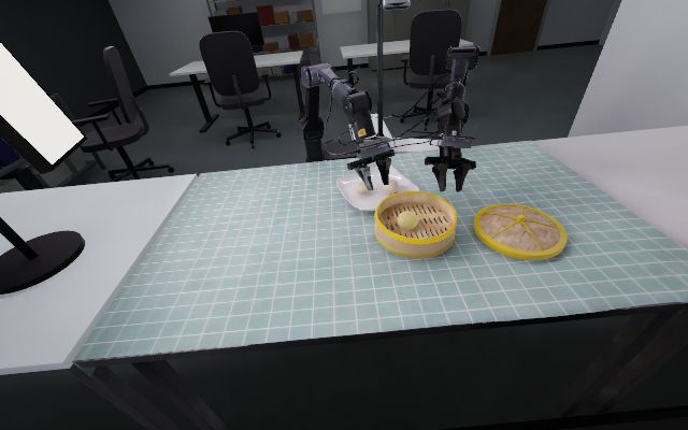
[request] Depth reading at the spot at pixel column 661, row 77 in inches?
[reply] 54.9
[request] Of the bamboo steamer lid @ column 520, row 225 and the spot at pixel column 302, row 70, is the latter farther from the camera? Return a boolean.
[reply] true
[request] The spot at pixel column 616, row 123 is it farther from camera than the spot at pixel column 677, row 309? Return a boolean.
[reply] true
